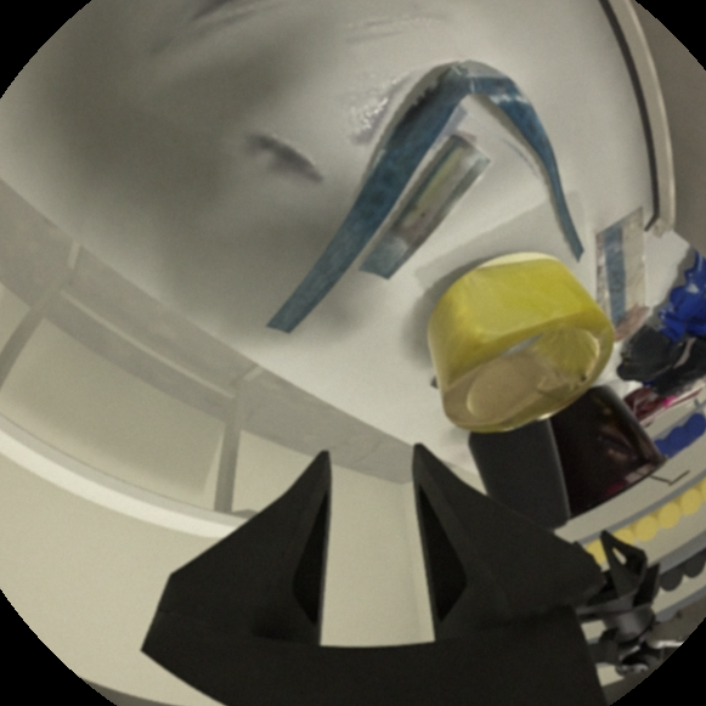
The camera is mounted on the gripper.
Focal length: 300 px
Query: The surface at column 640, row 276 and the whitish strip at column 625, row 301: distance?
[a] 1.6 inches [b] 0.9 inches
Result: b
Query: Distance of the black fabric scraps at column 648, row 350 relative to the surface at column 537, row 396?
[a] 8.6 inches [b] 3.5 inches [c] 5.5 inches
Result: c
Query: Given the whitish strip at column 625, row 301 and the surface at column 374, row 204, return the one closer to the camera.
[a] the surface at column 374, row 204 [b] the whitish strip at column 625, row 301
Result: a
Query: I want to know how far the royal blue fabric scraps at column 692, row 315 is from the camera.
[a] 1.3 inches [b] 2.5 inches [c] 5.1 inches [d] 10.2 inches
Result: c
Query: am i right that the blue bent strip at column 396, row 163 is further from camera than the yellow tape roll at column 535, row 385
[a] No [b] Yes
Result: a
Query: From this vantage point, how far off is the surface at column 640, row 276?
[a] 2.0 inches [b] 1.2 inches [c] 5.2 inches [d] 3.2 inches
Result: c
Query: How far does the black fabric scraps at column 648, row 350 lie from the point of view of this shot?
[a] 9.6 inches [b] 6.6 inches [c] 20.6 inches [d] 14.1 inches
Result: b
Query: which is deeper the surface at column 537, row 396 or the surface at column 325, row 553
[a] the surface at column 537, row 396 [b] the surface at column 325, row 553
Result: a
